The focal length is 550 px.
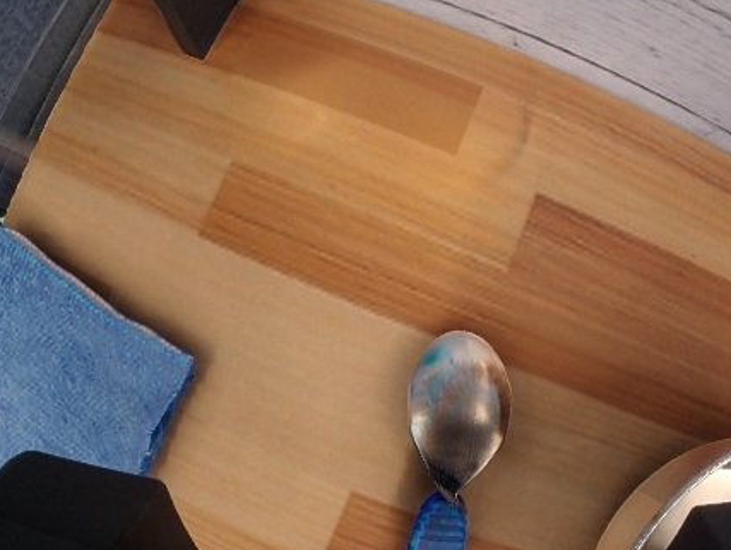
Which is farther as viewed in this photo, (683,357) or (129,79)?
(129,79)

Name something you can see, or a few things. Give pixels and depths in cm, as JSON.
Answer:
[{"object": "cloth", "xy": [21, 374], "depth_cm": 17.6}, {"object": "blue handled spoon", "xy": [475, 384], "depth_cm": 16.1}]

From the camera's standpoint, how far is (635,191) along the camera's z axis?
0.18m

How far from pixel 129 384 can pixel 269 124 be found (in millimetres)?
102

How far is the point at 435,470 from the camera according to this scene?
0.520ft

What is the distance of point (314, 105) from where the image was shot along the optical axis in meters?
0.19

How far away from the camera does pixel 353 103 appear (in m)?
0.19

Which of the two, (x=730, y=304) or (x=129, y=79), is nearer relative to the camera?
(x=730, y=304)

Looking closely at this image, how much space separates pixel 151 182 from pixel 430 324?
11.2cm

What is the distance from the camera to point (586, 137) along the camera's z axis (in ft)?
0.59

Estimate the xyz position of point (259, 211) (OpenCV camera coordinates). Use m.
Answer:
(-0.036, -0.022, 0.186)

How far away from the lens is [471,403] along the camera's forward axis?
159 millimetres

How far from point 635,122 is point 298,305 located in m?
0.14

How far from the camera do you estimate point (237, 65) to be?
0.19 meters

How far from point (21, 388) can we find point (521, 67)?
219mm

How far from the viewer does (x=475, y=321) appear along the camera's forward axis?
0.18 m

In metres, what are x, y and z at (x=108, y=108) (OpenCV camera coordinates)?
(-0.102, -0.064, 0.194)
